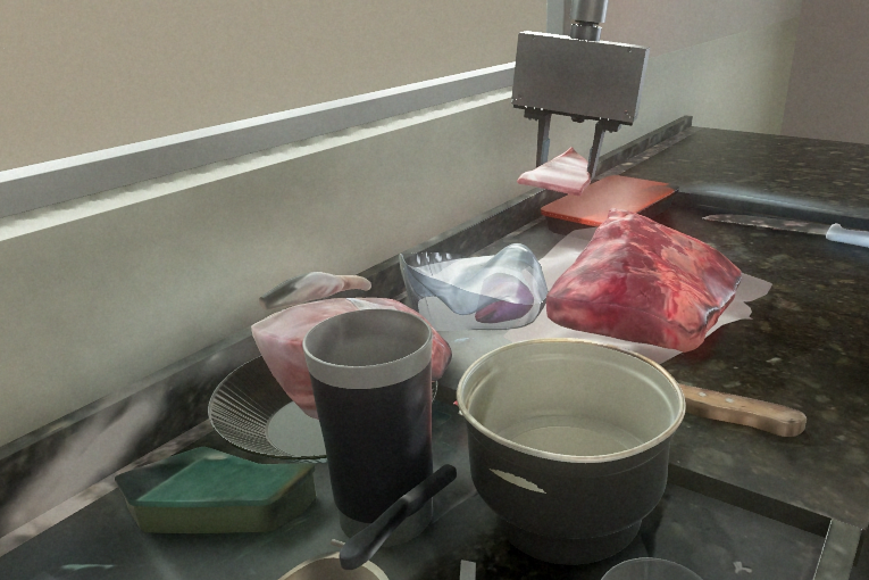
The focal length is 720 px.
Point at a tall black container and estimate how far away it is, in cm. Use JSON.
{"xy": [375, 457], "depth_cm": 55.1}
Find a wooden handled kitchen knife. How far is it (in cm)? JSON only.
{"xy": [782, 423], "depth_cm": 68.7}
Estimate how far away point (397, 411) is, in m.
0.536
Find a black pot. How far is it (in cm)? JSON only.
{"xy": [582, 435], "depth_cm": 66.5}
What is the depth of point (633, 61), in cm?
83.1
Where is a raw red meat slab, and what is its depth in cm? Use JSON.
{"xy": [643, 259], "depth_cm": 90.4}
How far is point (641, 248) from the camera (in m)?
0.934
